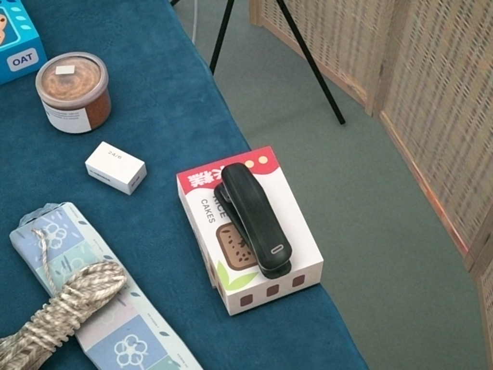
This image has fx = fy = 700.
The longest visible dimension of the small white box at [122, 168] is 6.8 cm.
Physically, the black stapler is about 12.9 cm in length.
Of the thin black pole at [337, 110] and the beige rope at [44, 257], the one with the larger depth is the thin black pole.
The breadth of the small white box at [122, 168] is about 4.4 cm.
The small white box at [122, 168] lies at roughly 84.2 cm from the camera.
